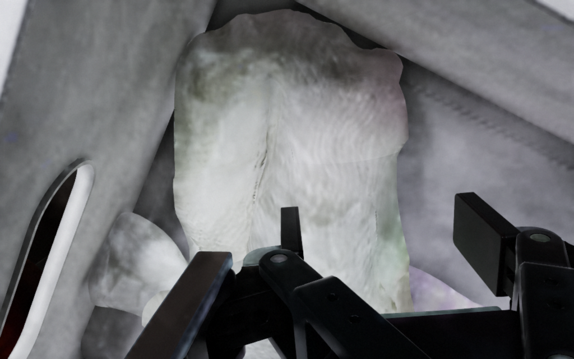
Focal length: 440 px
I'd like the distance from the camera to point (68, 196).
1.059 m

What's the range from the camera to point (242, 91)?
0.223 m

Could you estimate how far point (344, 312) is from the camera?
0.092 m

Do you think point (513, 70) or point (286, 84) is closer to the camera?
point (513, 70)

